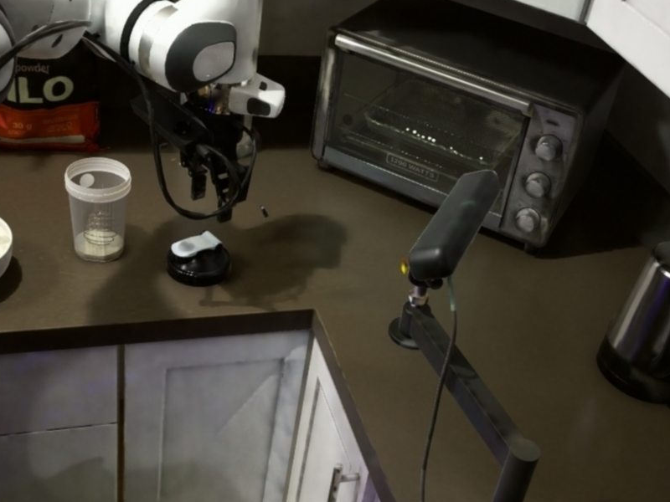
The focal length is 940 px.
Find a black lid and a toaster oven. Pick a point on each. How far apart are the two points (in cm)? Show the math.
Black lid: at (195, 269), depth ≈ 137.8 cm
Toaster oven: at (411, 129), depth ≈ 156.7 cm
Offset in the image plane ≈ 40.1 cm
Depth offset = 156.7 - 137.8 = 18.9 cm
Total distance = √(offset in the image plane² + depth offset²) = √(40.1² + 18.9²) = 44.3 cm
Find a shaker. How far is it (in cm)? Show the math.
Location: (95, 210)
Edges: (97, 157), (97, 261)
Apparent size = 261 - 157 = 104 px
True size ≈ 15.2 cm
Depth = focal length · true size / apparent size = 940 · 15.2 / 104 = 137.4 cm
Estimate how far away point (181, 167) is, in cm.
164.3
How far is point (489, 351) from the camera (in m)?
1.365
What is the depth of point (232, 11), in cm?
115.8
